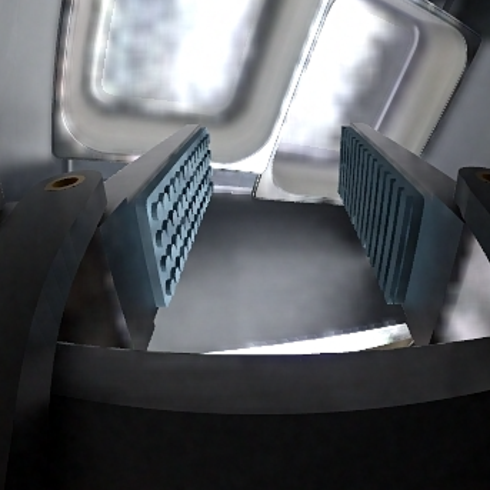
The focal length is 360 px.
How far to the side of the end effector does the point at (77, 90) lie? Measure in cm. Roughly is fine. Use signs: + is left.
23
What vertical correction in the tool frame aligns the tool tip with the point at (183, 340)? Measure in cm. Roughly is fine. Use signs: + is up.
-23
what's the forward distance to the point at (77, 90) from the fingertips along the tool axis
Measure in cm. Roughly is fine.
28
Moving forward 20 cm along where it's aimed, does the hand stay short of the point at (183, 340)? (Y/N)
N
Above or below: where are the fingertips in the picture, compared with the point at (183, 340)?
above
